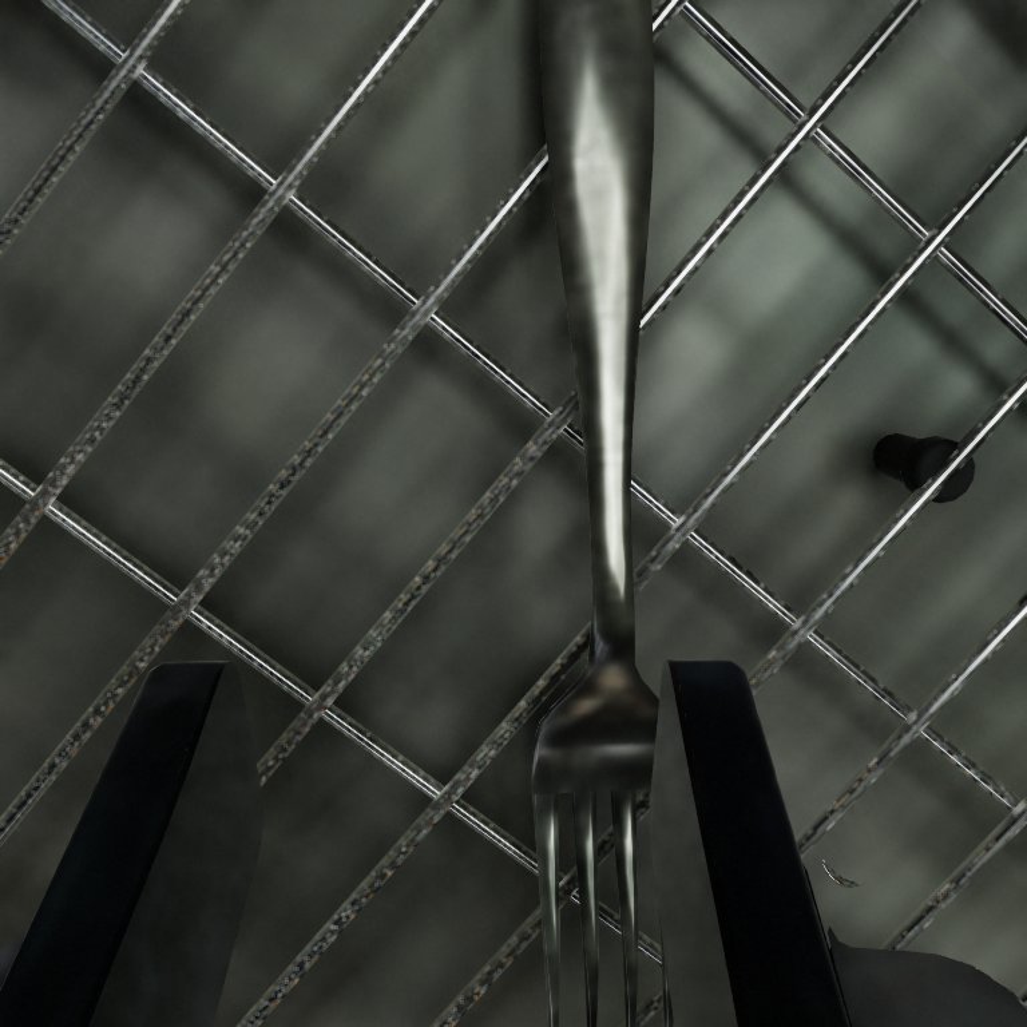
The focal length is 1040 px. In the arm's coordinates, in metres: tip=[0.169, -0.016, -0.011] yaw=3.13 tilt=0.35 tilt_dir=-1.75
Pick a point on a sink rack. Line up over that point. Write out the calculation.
Sink rack: pixel (356, 96)
Going straight down, the gripper lands at: (450, 547)
Error right in the picture ≈ -0.013 m
Error up in the picture ≈ 0.068 m
Picture right, in the arm's axes = (cos(yaw), sin(yaw)) = (cos(3.13), sin(3.13)) = (-1.000, 0.012)
Picture up, in the arm's axes = (-sin(yaw), cos(yaw)) = (-0.012, -1.000)
Move = error right × picture right + error up × picture up = -0.013 × (-1.000, 0.012) + 0.068 × (-0.012, -1.000) = (0.012, -0.068) m
New position = tip + move = (0.169, -0.016) + (0.012, -0.068) = (0.181, -0.084) m
Distance to move = √(0.012² + (-0.068)²) = 0.069 m
Lined up to begin with (within 0.02 m)? 0.069 ≥ 0.02, so no
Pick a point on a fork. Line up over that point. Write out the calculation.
Fork: pixel (619, 75)
Going straight down, the gripper lands at: (450, 547)
Error right in the picture ≈ 0.024 m
Error up in the picture ≈ 0.069 m
Picture right, in the arm's axes = (cos(yaw), sin(yaw)) = (cos(3.13), sin(3.13)) = (-1.000, 0.012)
Picture up, in the arm's axes = (-sin(yaw), cos(yaw)) = (-0.012, -1.000)
Move = error right × picture right + error up × picture up = 0.024 × (-1.000, 0.012) + 0.069 × (-0.012, -1.000) = (-0.025, -0.069) m
New position = tip + move = (0.169, -0.016) + (-0.025, -0.069) = (0.144, -0.085) m
Distance to move = √((-0.025)² + (-0.069)²) = 0.073 m
Lined up to begin with (within 0.02 m)? 0.073 ≥ 0.02, so no
